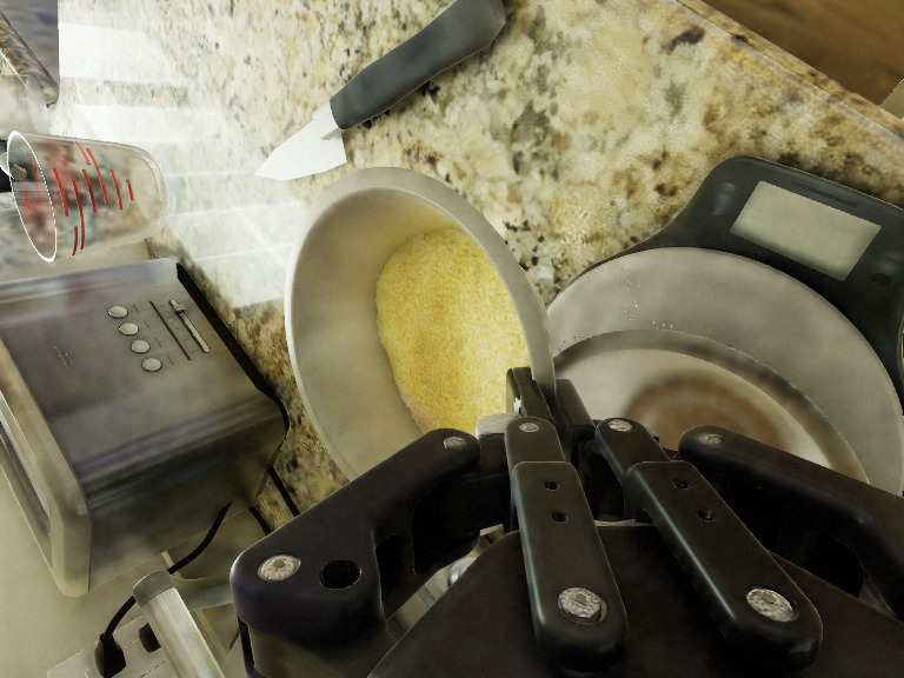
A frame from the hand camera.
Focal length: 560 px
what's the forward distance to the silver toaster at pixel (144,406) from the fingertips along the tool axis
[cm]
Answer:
27.3 centimeters
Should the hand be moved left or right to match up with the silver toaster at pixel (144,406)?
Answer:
left
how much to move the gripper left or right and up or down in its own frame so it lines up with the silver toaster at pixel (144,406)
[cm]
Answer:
28.3 centimeters to the left, 13.5 centimeters down
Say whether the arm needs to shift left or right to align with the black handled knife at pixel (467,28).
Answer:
left
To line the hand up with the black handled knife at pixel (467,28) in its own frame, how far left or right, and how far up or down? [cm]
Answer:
1.5 centimeters to the left, 13.1 centimeters up
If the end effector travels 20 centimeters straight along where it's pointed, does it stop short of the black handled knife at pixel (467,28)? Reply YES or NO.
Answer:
NO
